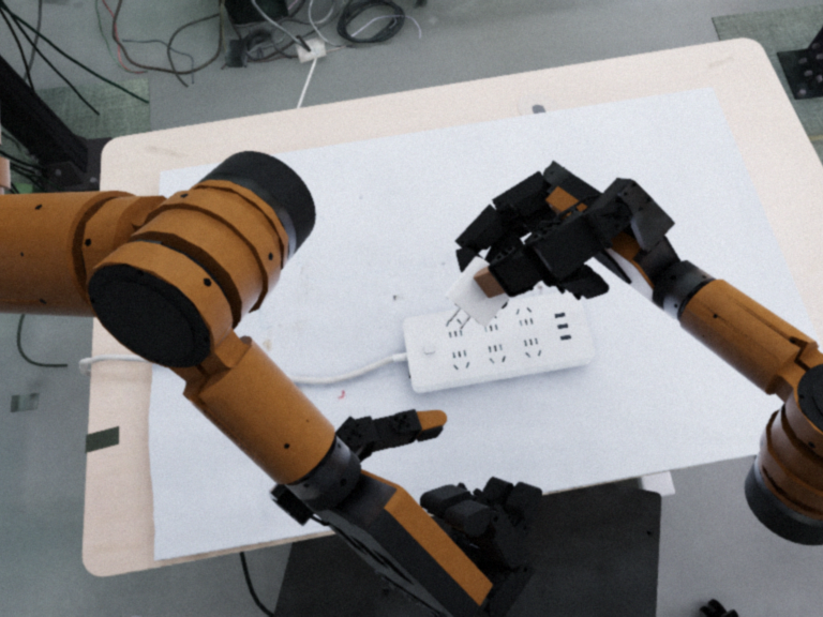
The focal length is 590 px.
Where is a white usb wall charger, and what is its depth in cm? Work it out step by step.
Pixel: (470, 295)
Opposite edges: (455, 282), (496, 314)
Span in pixels = √((496 - 455)² + (314 - 282)²) = 52 px
True span ≈ 4.8 cm
Distance from the camera = focal length × true span / span in pixels = 590 × 4.8 / 52 = 54.5 cm
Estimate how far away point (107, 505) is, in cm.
66.9
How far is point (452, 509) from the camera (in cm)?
42.5
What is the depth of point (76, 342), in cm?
144.0
